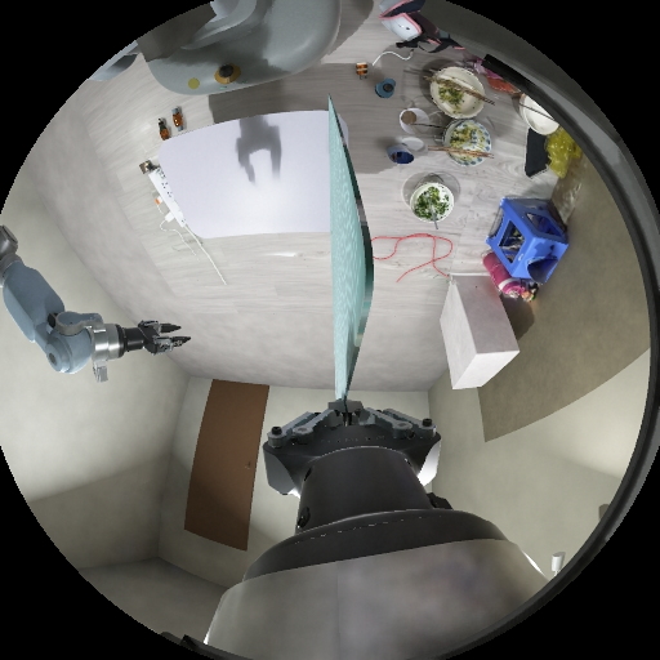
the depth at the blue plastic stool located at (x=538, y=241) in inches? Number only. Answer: 25.5
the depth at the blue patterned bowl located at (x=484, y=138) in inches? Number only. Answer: 21.7
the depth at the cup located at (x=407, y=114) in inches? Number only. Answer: 22.3
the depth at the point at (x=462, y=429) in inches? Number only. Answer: 64.1
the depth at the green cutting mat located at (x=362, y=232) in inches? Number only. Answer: 2.5
